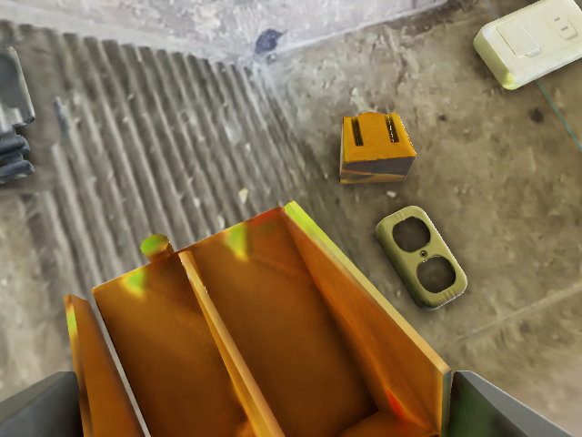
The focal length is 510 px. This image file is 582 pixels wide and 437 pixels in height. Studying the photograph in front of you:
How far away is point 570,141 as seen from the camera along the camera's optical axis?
49.8cm

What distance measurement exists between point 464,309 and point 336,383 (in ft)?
1.110

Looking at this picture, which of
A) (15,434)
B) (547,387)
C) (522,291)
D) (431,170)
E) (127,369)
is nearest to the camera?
(15,434)

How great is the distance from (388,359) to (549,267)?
41.1 centimetres

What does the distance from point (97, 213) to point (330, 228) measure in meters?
0.191

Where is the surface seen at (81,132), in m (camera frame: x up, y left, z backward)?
(0.058, 0.142, -0.346)

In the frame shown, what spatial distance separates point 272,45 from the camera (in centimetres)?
49.1

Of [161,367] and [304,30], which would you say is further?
[304,30]

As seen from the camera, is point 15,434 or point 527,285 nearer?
point 15,434

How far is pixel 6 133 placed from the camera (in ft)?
0.987

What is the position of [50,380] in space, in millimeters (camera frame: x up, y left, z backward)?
(-26, 38, -81)

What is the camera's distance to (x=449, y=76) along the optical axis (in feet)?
1.672

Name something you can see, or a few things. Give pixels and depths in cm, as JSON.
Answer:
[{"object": "small orange box", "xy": [374, 153], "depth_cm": 41.3}, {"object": "cream double socket cover plate", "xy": [400, 258], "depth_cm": 42.4}]

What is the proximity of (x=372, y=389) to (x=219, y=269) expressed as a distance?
0.047 meters

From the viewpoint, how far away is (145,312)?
0.407 ft

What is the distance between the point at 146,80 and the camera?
399mm

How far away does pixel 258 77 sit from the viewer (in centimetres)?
47.5

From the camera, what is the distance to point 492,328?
1.412ft
